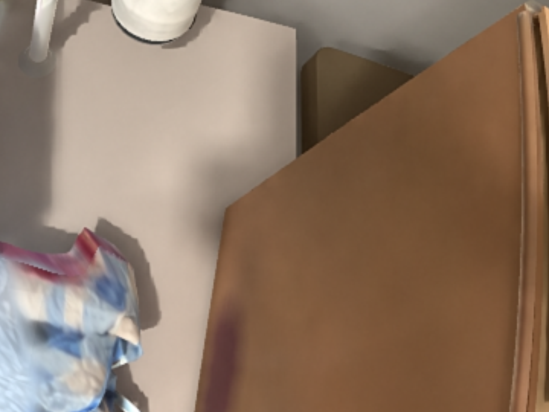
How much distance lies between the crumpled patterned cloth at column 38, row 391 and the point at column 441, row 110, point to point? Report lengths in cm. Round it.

About 29 cm.

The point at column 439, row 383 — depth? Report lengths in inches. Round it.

Around 9 in.

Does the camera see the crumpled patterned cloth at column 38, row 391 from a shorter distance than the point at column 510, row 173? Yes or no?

no

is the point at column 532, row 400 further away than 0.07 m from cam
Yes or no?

yes

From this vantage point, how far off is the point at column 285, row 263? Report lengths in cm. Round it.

Close to 39 cm.

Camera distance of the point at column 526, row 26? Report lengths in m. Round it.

That's 0.22 m.

